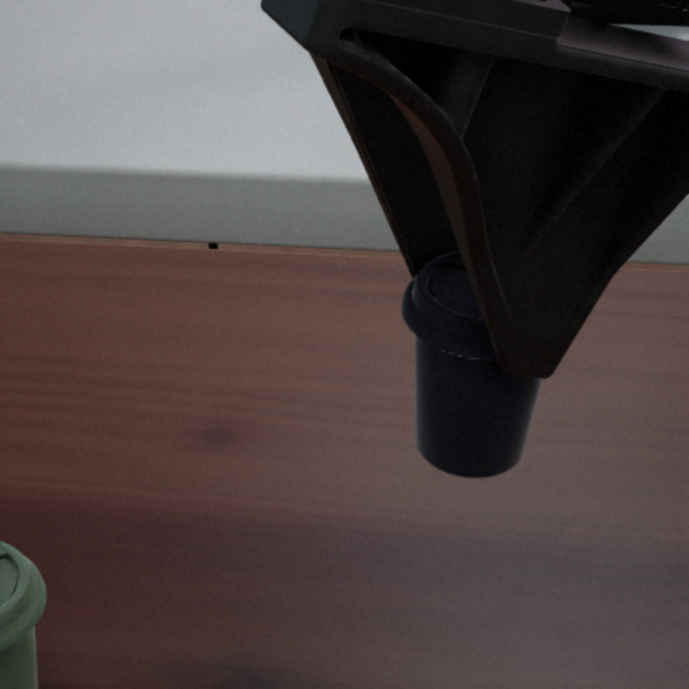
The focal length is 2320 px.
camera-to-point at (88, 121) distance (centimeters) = 72.6
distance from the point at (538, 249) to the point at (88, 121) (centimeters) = 29.6
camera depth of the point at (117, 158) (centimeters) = 70.7
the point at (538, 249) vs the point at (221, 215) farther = point at (221, 215)
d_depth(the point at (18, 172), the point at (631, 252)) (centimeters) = 24.3
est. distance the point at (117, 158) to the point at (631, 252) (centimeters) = 27.6
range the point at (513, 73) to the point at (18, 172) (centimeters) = 30.7
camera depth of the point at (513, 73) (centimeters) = 43.0
